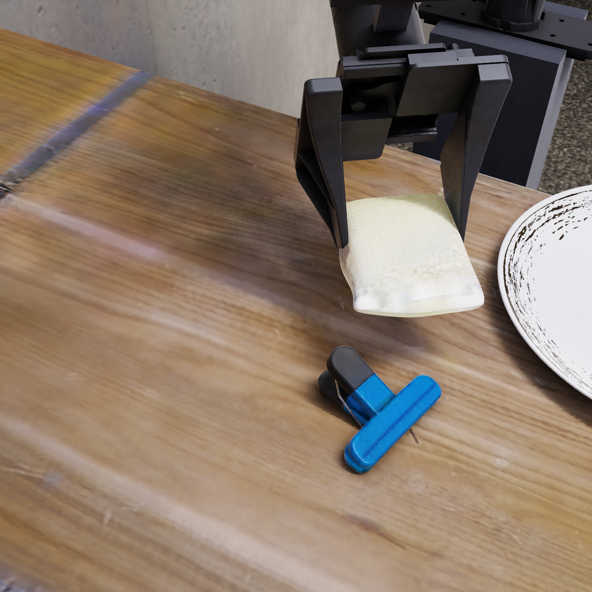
- lens-to-spot at pixel [236, 57] distance: 139.5 cm
- lens-to-spot at pixel [430, 26] distance: 229.5 cm
- lens-to-pale yellow sponge at [384, 259] distance: 51.4 cm
- lens-to-spot at pixel [518, 472] distance: 48.7 cm
- lens-to-spot at pixel [556, 512] distance: 46.8 cm
